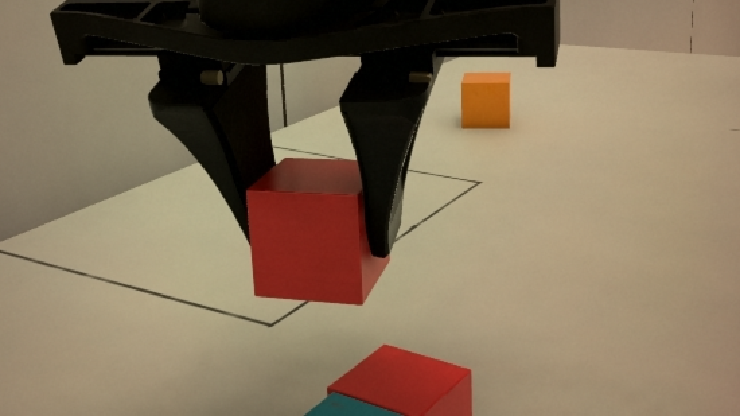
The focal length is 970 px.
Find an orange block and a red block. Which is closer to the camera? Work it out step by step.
Orange block: pixel (487, 92), depth: about 80.3 cm
Red block: pixel (289, 213), depth: about 32.6 cm
Compare the depths: 32.6 < 80.3
Closer: red block
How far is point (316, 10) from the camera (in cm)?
28.0
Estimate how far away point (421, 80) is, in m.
0.290
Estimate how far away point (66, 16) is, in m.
0.323
